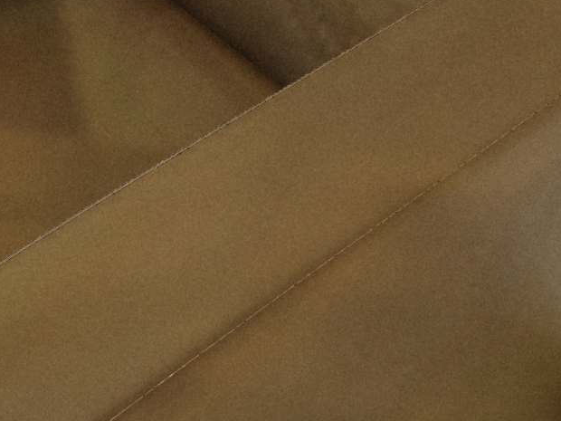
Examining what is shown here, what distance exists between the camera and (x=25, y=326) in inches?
24.01

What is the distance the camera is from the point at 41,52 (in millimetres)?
1069

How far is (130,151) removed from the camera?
3.312 feet

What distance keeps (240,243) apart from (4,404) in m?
0.138

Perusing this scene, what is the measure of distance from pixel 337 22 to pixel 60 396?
21.20 inches

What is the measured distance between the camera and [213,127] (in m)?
1.043

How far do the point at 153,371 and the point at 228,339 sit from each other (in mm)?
40

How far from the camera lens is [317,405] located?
0.746 meters

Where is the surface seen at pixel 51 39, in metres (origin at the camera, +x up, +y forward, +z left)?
(0.136, 1.081, 0.182)

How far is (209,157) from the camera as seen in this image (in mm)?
691

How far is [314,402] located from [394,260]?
0.312 feet

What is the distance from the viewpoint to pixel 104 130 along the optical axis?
1.020 metres

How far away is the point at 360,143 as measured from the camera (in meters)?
0.709

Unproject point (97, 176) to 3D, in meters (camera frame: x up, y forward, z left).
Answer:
(0.025, 0.989, 0.133)

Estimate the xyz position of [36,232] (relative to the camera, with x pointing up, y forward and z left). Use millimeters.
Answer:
(-15, 947, 169)

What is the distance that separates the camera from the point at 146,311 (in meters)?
0.621
